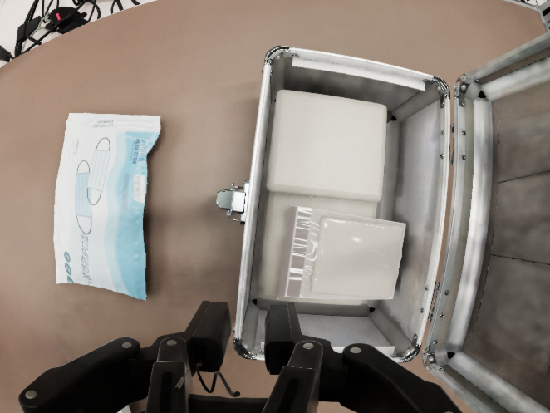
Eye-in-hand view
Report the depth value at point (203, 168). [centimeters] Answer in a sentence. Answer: From where the picture was taken, point (203, 168) is about 32.7 centimeters away.
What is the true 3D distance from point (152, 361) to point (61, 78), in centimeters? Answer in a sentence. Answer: The distance from point (152, 361) to point (61, 78) is 42.9 centimeters.
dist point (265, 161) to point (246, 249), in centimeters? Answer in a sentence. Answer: Between point (265, 161) and point (246, 249), the distance is 13.0 centimeters.
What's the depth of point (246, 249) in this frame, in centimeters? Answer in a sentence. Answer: From the lens, point (246, 249) is about 20.9 centimeters away.
